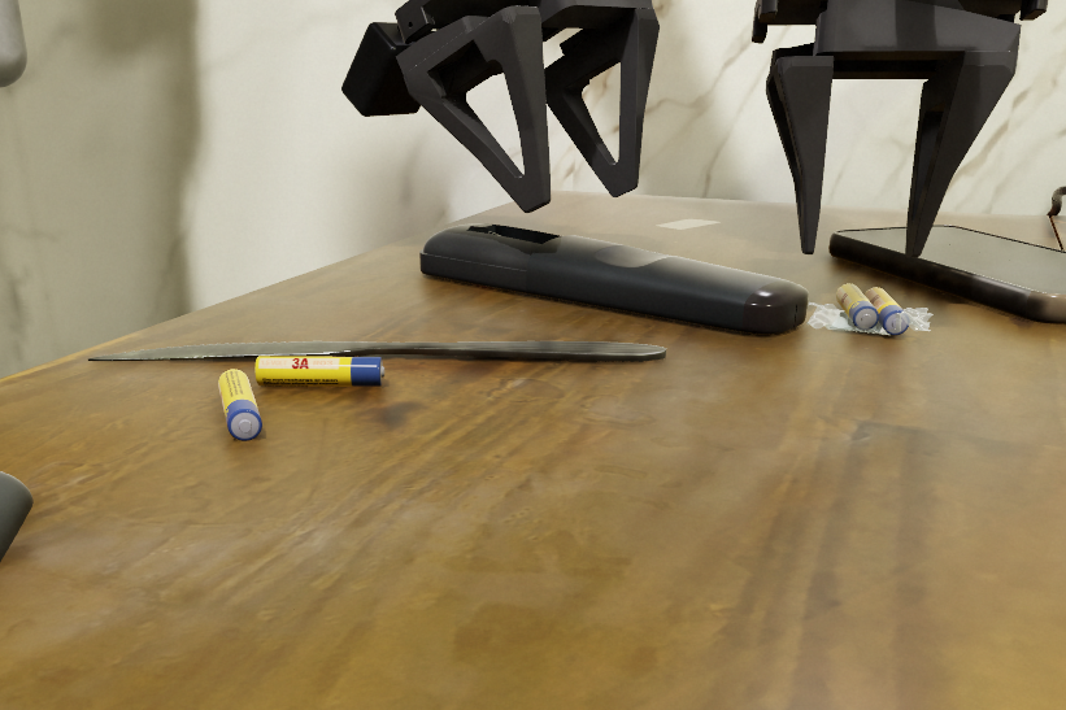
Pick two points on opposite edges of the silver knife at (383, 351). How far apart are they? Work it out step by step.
Actual size: about 20.3 cm
Endpoints: (132, 351), (665, 351)
Apparent size = 665 - 132 = 533 px
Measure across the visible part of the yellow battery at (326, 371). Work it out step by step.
Actual size: about 4.4 cm
Endpoints: (254, 371), (384, 371)
Apparent size = 384 - 254 = 130 px
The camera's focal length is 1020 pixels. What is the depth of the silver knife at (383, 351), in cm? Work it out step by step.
Depth = focal length * actual size / apparent size = 1020 * 20.3 / 533 = 38.8 cm
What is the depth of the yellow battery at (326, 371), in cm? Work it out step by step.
Depth = focal length * actual size / apparent size = 1020 * 4.4 / 130 = 34.5 cm
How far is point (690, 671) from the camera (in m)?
0.195
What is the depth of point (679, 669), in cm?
19.6
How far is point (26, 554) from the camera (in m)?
0.240
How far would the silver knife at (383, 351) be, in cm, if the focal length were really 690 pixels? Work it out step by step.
Depth = focal length * actual size / apparent size = 690 * 20.3 / 533 = 26.3 cm
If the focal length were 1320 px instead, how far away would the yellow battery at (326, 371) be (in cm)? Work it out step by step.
Depth = focal length * actual size / apparent size = 1320 * 4.4 / 130 = 44.7 cm
